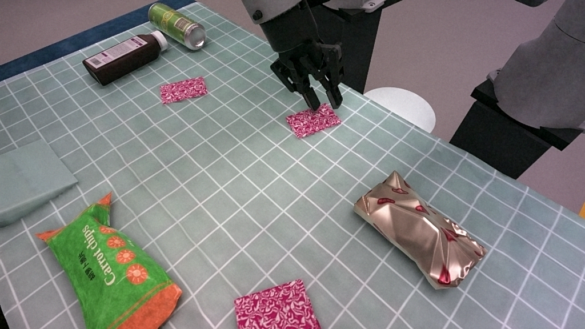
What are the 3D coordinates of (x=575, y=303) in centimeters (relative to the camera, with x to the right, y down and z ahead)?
(33.5, 16.5, 35.7)

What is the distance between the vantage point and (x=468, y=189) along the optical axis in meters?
0.451

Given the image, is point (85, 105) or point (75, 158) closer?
point (75, 158)

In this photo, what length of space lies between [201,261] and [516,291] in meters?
0.392

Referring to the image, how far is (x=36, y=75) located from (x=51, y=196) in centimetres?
34.3

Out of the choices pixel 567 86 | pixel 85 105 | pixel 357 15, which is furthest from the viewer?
pixel 357 15

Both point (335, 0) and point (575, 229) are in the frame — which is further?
point (335, 0)

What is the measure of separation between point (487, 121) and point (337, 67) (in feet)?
1.071

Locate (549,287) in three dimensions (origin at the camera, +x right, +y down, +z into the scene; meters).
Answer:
(0.313, 0.149, 0.367)

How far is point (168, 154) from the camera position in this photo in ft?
1.641

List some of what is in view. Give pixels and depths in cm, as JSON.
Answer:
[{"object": "gold foil bag", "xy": [392, 200], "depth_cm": 38.5}, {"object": "brown bottle", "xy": [117, 57], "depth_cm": 59.3}, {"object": "dark blue cloth", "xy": [128, 23], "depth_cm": 74.8}, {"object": "green drink can", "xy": [182, 25], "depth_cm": 63.3}, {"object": "light green dustpan", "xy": [24, 189], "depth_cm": 44.2}]

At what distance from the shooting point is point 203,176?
1.551 feet

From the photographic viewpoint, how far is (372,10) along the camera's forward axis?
73.6cm

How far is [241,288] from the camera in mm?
374

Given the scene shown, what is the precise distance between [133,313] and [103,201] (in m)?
0.173

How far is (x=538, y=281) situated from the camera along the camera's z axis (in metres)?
0.371

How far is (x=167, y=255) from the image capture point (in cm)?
39.9

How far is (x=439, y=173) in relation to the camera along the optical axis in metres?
0.469
